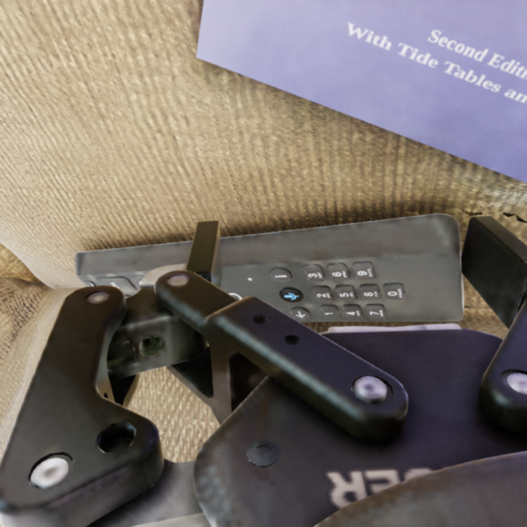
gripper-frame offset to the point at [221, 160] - Left by 0.042 m / up by 0.024 m / forward by 0.009 m
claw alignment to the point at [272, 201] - Left by 0.023 m / up by 0.005 m
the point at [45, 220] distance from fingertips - 0.149 m
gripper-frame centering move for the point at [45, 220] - Left by 0.135 m / down by 0.021 m
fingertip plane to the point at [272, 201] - 0.016 m
